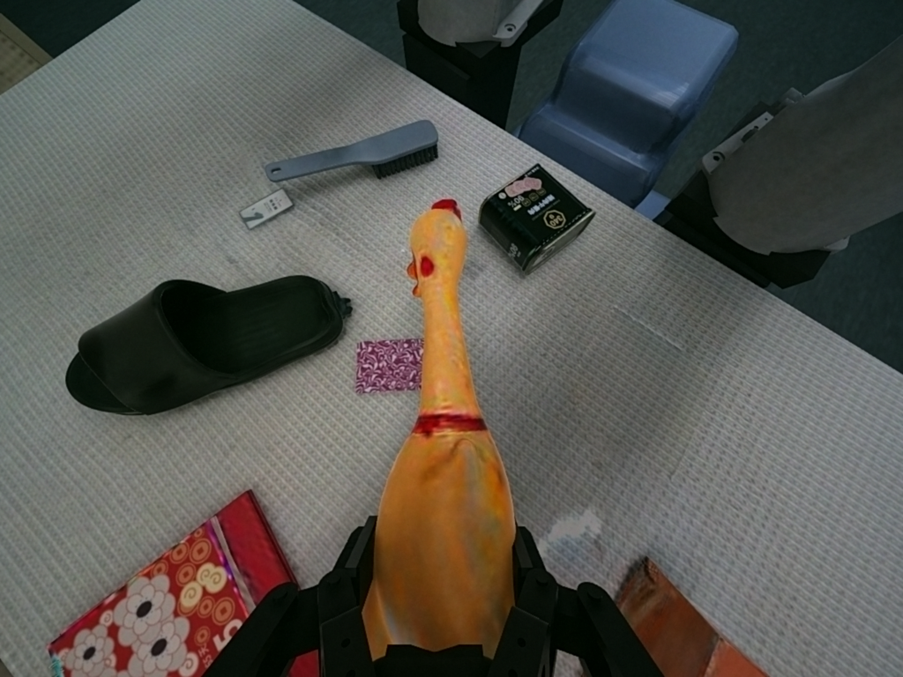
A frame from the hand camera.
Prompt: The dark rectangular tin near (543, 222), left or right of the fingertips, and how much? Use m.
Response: 0.105 right

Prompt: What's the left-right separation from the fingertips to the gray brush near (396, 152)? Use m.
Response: 0.063 left

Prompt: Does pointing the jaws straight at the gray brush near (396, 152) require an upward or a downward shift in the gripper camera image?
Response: up

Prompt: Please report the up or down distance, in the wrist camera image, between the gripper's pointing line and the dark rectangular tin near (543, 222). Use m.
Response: 0.238 up

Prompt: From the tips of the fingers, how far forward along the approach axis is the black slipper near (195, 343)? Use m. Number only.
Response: 0.131

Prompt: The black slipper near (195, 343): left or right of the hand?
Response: left

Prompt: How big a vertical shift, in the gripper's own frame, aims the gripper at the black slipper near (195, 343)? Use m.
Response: 0.107 up

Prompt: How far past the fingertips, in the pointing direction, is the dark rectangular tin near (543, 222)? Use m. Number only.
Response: 0.130

